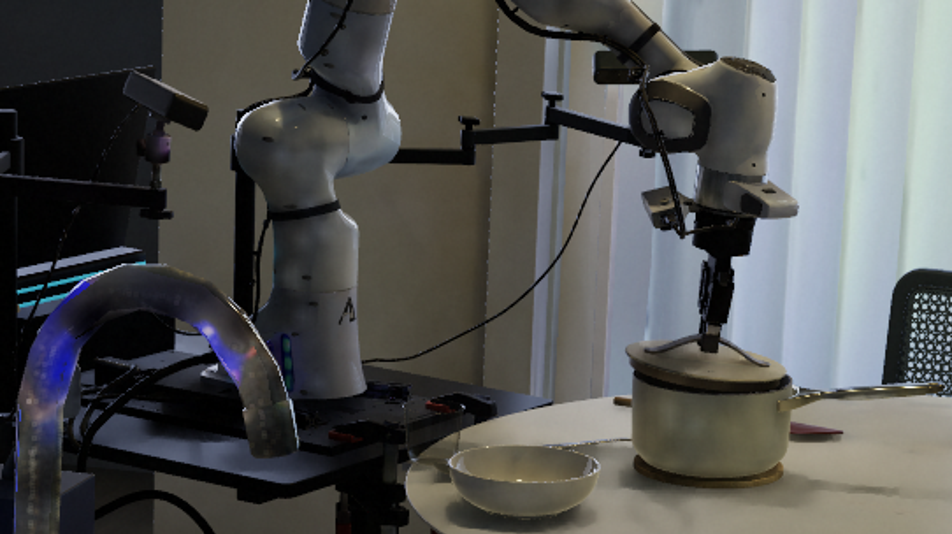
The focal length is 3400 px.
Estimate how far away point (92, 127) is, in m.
4.68
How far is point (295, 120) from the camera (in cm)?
431.5
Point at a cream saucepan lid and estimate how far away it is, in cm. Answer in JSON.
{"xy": [721, 371], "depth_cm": 414.1}
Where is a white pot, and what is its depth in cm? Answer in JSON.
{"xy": [719, 434], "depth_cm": 412.2}
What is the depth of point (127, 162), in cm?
478.0
